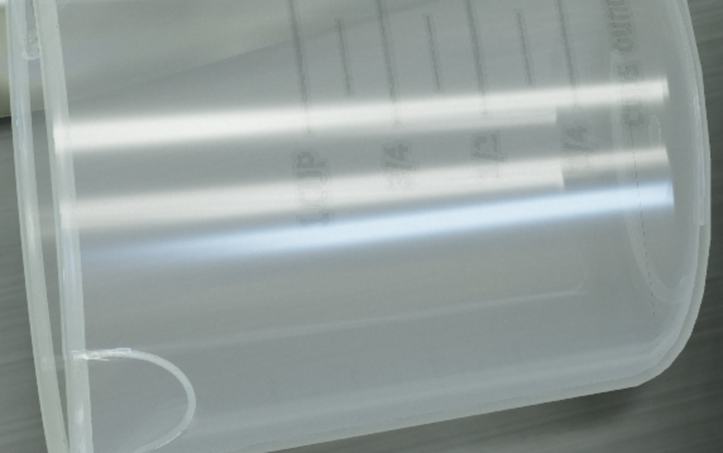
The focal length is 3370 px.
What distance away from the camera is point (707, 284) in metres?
0.493

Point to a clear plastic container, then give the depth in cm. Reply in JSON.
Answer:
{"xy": [430, 176], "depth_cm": 42.4}

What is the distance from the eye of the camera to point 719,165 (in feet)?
1.663

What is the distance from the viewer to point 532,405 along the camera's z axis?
480 millimetres

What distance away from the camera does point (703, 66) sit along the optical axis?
1.704 feet

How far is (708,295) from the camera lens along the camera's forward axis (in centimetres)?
49.2
